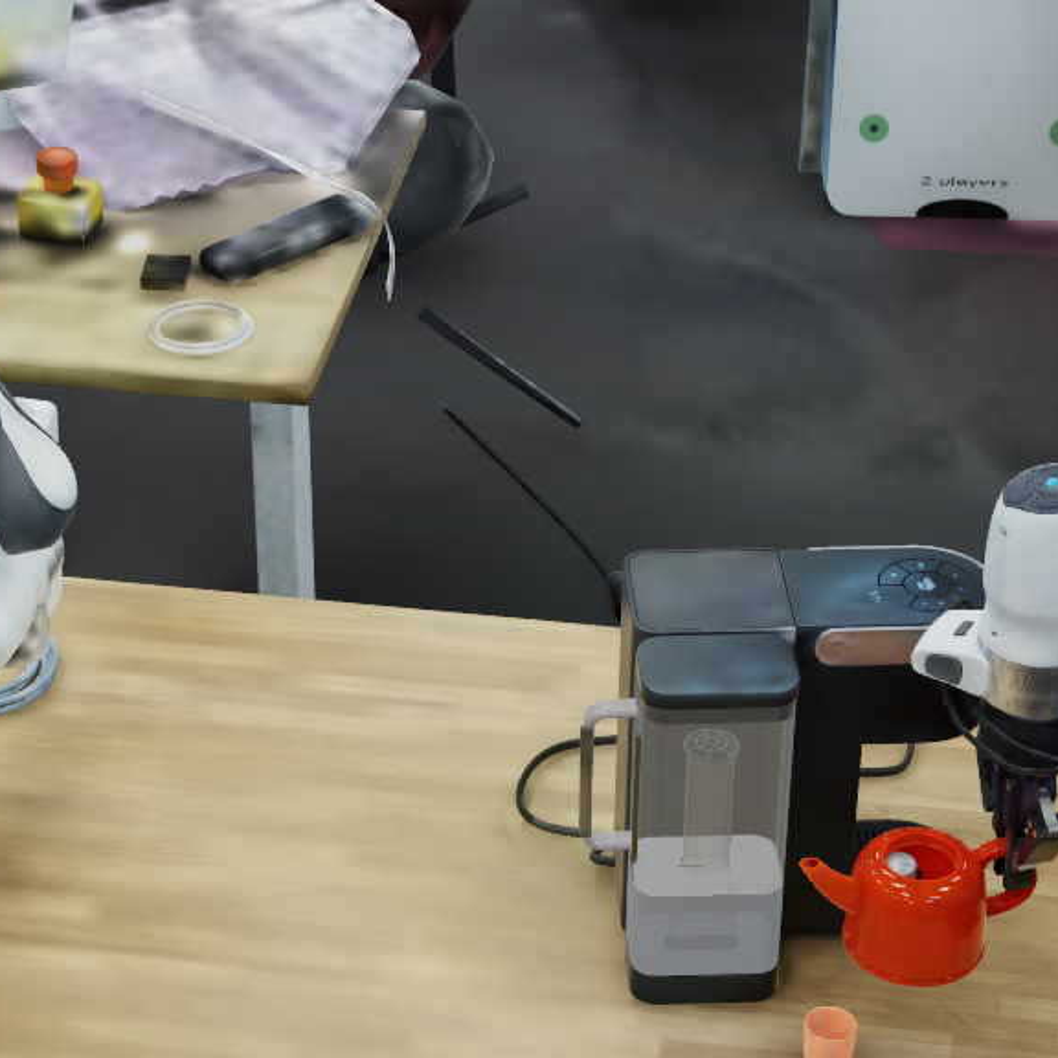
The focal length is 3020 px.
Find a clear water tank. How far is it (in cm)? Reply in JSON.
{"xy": [676, 906], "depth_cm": 236.7}
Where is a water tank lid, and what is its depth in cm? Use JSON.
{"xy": [671, 658], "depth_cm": 229.8}
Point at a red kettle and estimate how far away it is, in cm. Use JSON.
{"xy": [941, 934], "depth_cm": 227.5}
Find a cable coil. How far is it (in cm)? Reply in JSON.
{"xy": [48, 669], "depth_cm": 280.7}
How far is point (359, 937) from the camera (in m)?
2.50
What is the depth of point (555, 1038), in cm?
239.1
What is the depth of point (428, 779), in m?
2.68
